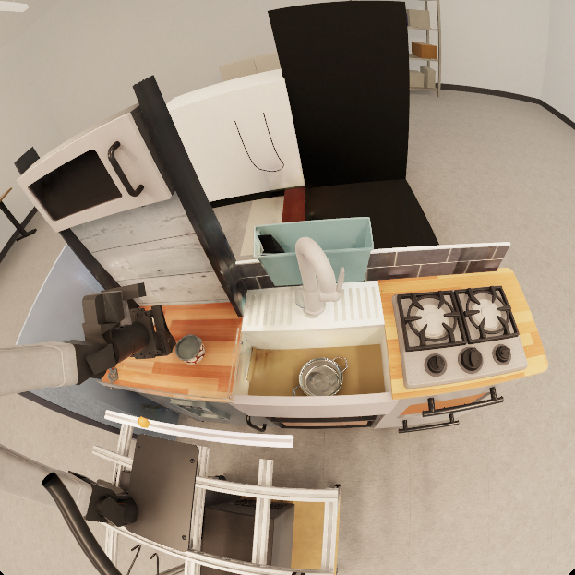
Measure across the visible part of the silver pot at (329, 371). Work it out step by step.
Real size ≈ 9.9 cm
Opposite edges: (299, 376), (343, 375)
Apparent size = √((343 − 299)² + (376 − 375)²) = 44 px
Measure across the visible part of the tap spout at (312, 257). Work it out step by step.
Real size ≈ 8.7 cm
Opposite edges: (308, 237), (321, 292)
Apparent size = √((321 − 308)² + (292 − 237)²) = 57 px
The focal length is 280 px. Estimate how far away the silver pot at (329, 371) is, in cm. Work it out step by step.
Distance from the camera = focal length × real size / apparent size = 280 × 9.9 / 44 = 63.0 cm
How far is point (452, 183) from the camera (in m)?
1.61
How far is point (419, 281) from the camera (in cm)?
61.0
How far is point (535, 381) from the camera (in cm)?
78.6
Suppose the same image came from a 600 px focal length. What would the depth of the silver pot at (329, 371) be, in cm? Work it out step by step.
Distance from the camera = focal length × real size / apparent size = 600 × 9.9 / 44 = 135.0 cm
